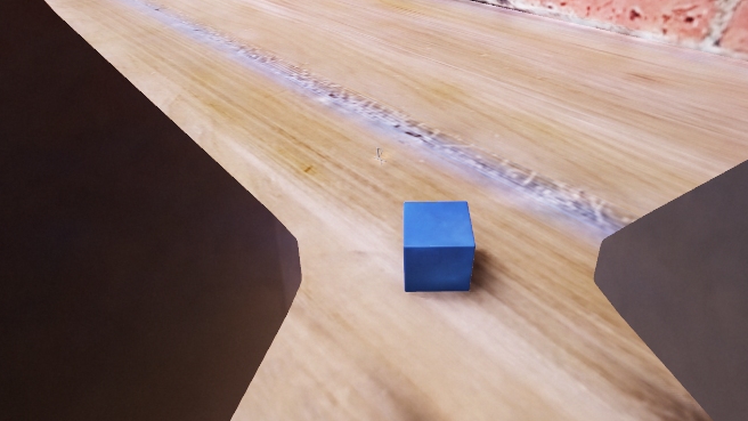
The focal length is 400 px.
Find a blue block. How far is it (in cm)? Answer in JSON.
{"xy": [429, 268], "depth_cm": 14.6}
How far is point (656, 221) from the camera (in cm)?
7.6
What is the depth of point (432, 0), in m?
0.486
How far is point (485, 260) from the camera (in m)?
0.168
